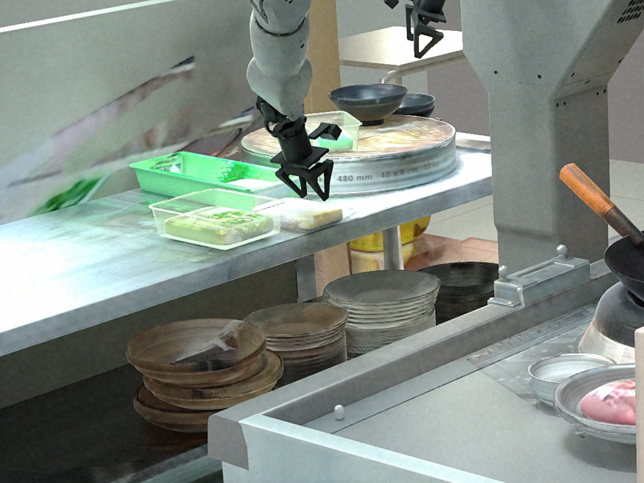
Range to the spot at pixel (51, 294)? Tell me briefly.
Roughly 3.14 m from the viewpoint.
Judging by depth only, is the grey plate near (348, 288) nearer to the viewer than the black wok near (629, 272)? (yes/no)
No
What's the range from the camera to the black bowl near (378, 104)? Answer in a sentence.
The black bowl near (378, 104) sits about 3.92 m away.
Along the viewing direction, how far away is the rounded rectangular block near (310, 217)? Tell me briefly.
Somewhere near 3.44 m.
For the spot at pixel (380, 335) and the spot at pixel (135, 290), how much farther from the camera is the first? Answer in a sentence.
The spot at pixel (380, 335) sits 0.59 m further back.
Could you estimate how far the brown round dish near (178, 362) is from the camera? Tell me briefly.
Depth: 3.52 m.
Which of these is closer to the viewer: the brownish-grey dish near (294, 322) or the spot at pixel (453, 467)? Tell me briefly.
The spot at pixel (453, 467), by the look of it.
